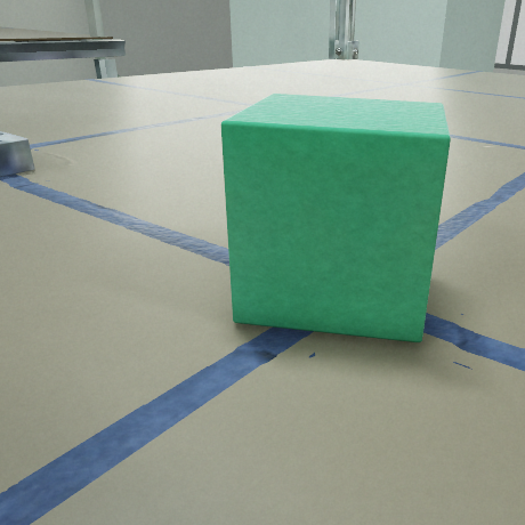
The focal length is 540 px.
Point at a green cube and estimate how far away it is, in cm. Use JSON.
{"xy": [299, 188], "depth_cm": 12.1}
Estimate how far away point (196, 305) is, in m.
0.151
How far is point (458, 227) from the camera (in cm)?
21.2
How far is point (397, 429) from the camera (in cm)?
10.9
